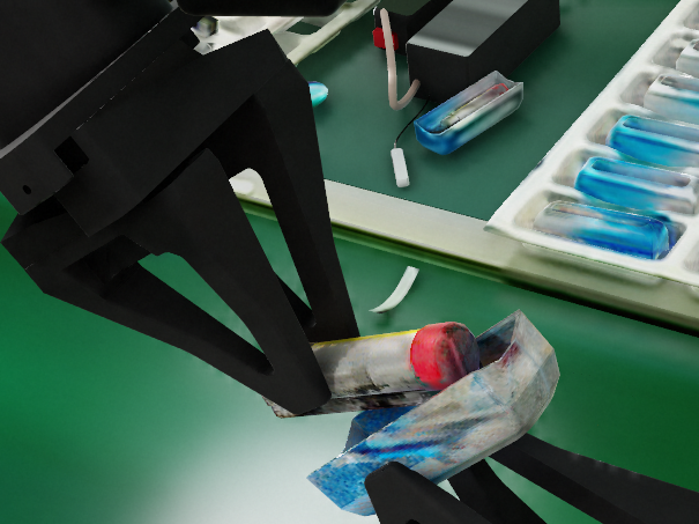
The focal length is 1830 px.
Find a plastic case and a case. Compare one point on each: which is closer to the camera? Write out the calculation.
Plastic case: pixel (481, 413), depth ≈ 43.8 cm
Case: pixel (451, 134), depth ≈ 120.3 cm
Compare the depths: 43.8 < 120.3
Closer: plastic case
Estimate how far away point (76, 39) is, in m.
0.43
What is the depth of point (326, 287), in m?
0.47
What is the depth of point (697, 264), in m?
1.08
